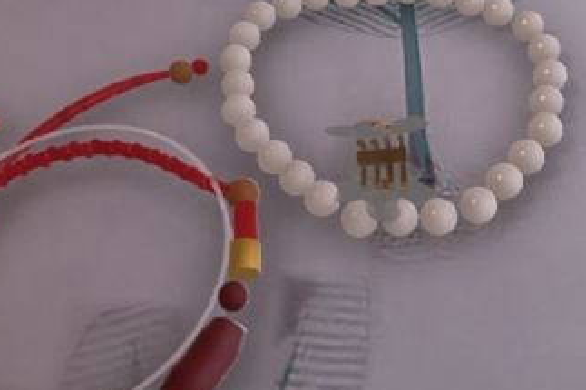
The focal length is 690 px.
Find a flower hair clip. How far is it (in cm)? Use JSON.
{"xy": [376, 193], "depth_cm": 13.4}
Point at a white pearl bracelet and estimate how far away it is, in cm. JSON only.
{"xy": [236, 66], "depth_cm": 15.7}
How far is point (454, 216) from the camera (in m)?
0.132
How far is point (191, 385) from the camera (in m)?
0.107
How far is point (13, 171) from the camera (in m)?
0.139
